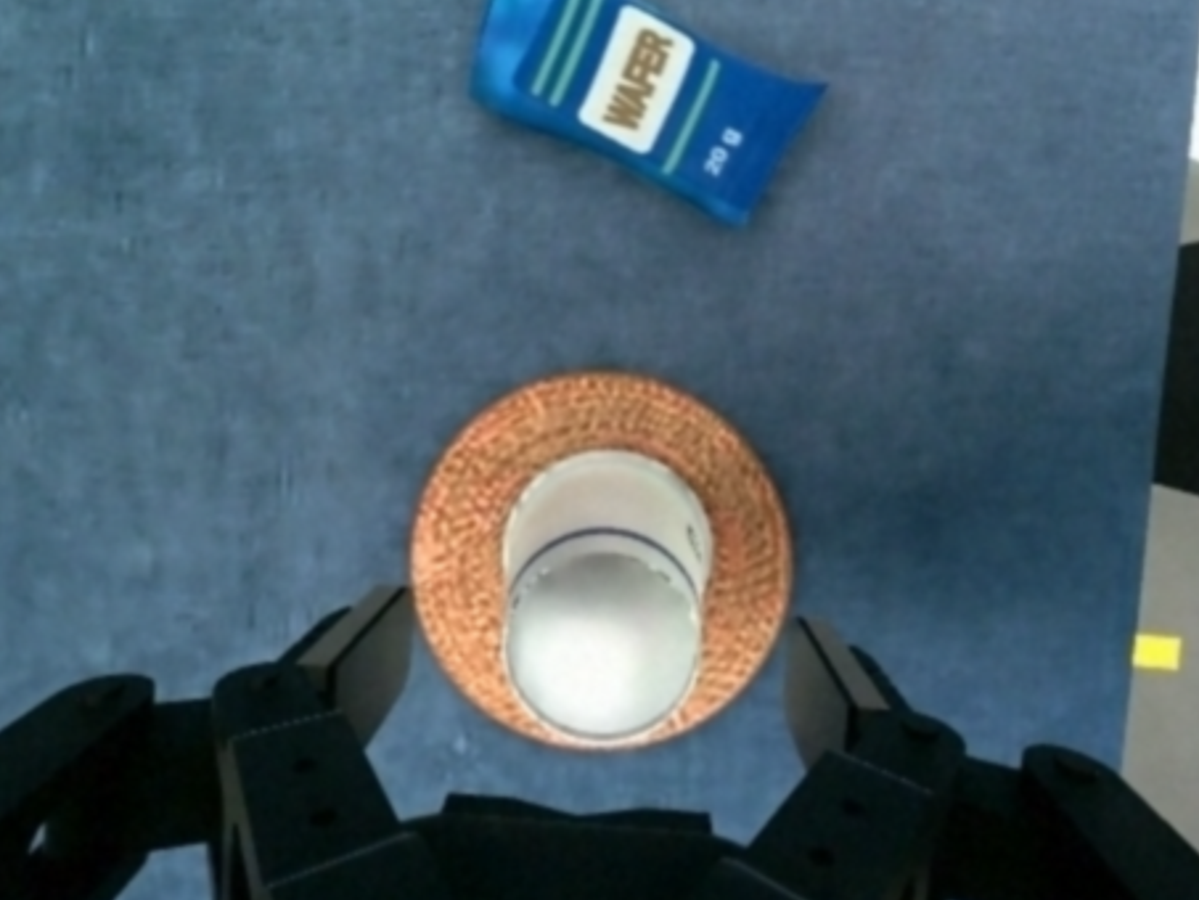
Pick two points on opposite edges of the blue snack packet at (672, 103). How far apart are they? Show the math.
Actual size ≈ 12.2 cm
Edge pixels: (484, 11), (780, 156)
Apparent size = √((780 − 484)² + (156 − 11)²) = 330 px
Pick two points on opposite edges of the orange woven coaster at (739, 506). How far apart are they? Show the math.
Actual size ≈ 15.6 cm
Edge pixels: (466, 427), (734, 695)
Apparent size = √((734 − 466)² + (695 − 427)²) = 379 px
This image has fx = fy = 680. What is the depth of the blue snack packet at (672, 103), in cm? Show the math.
Depth = focal length × actual size / apparent size = 680 × 12.2 / 330 = 25.1 cm
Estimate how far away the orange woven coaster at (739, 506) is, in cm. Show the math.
Depth = focal length × actual size / apparent size = 680 × 15.6 / 379 = 28.0 cm
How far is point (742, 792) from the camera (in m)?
0.287
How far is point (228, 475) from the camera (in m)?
0.282
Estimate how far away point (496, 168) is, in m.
0.274
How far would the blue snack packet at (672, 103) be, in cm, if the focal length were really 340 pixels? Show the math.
Depth = focal length × actual size / apparent size = 340 × 12.2 / 330 = 12.6 cm
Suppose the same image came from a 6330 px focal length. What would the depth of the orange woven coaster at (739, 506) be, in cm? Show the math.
Depth = focal length × actual size / apparent size = 6330 × 15.6 / 379 = 260.5 cm
